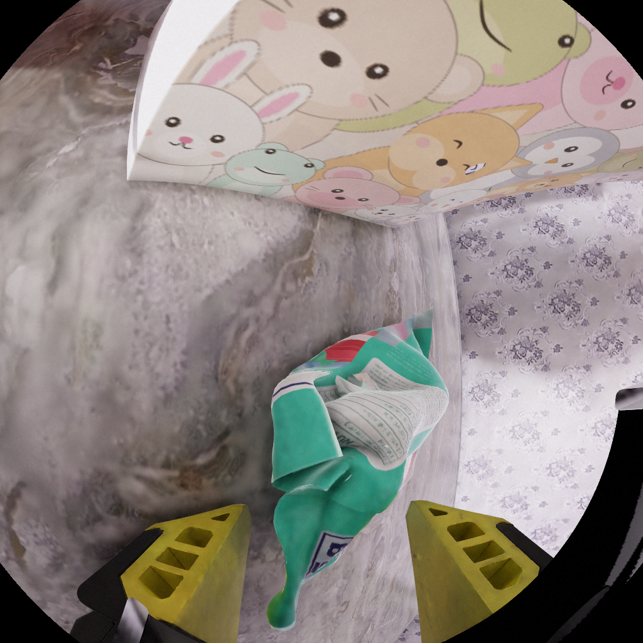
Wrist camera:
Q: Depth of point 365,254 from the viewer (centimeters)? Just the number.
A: 18.5
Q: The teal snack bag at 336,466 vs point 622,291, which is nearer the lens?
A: teal snack bag at 336,466
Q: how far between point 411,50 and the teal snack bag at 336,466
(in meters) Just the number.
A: 0.105
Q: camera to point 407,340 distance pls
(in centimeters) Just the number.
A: 15.9
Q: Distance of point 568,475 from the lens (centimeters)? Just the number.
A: 23.3
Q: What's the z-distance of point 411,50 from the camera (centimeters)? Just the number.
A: 3.8
